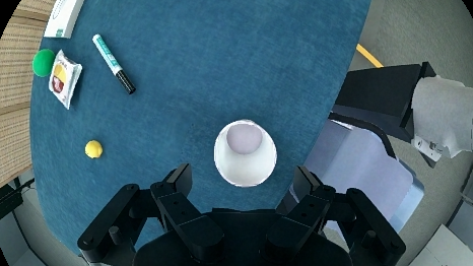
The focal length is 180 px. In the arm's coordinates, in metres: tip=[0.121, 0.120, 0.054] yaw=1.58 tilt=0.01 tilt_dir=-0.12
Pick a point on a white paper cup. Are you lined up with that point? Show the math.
White paper cup: at (234, 146)
Going straight down, the gripper lands at: (242, 138)
Error right in the picture ≈ -0.011 m
Error up in the picture ≈ -0.012 m
Picture right, in the arm's axes = (cos(yaw), sin(yaw)) = (cos(1.58), sin(1.58)) = (-0.009, 1.000)
Picture up, in the arm's axes = (-sin(yaw), cos(yaw)) = (-1.000, -0.009)
Move = error right × picture right + error up × picture up = -0.011 × (-0.009, 1.000) + (-0.012) × (-1.000, -0.009) = (0.012, -0.011) m
New position = tip + move = (0.121, 0.120) + (0.012, -0.011) = (0.133, 0.109) m
Length of the move = √(0.012² + (-0.011)²) = 0.016 m
Lined up (within 0.02 m)? 0.016 < 0.02, so yes
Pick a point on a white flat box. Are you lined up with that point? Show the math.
White flat box: at (68, 36)
Going straight down, the gripper lands at: (242, 138)
Error right in the picture ≈ -0.368 m
Error up in the picture ≈ 0.217 m
Picture right, in the arm's axes = (cos(yaw), sin(yaw)) = (cos(1.58), sin(1.58)) = (-0.009, 1.000)
Picture up, in the arm's axes = (-sin(yaw), cos(yaw)) = (-1.000, -0.009)
Move = error right × picture right + error up × picture up = -0.368 × (-0.009, 1.000) + 0.217 × (-1.000, -0.009) = (-0.214, -0.370) m
New position = tip + move = (0.121, 0.120) + (-0.214, -0.370) = (-0.093, -0.250) m
Length of the move = √((-0.214)² + (-0.370)²) = 0.427 m
Lined up (within 0.02 m)? 0.427 ≥ 0.02, so no
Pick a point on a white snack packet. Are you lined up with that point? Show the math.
White snack packet: at (63, 76)
Going straight down, the gripper lands at: (242, 138)
Error right in the picture ≈ -0.349 m
Error up in the picture ≈ 0.124 m
Picture right, in the arm's axes = (cos(yaw), sin(yaw)) = (cos(1.58), sin(1.58)) = (-0.009, 1.000)
Picture up, in the arm's axes = (-sin(yaw), cos(yaw)) = (-1.000, -0.009)
Move = error right × picture right + error up × picture up = -0.349 × (-0.009, 1.000) + 0.124 × (-1.000, -0.009) = (-0.121, -0.350) m
New position = tip + move = (0.121, 0.120) + (-0.121, -0.350) = (0.000, -0.230) m
Length of the move = √((-0.121)² + (-0.350)²) = 0.370 m
Lined up (within 0.02 m)? 0.370 ≥ 0.02, so no
